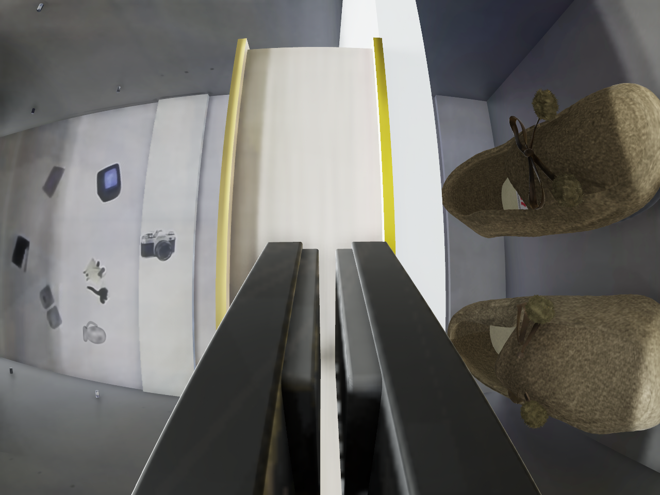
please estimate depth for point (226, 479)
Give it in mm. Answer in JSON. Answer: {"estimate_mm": 18}
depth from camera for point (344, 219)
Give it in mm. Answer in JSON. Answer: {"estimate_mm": 78}
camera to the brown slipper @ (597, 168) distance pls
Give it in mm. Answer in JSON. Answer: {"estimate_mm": 152}
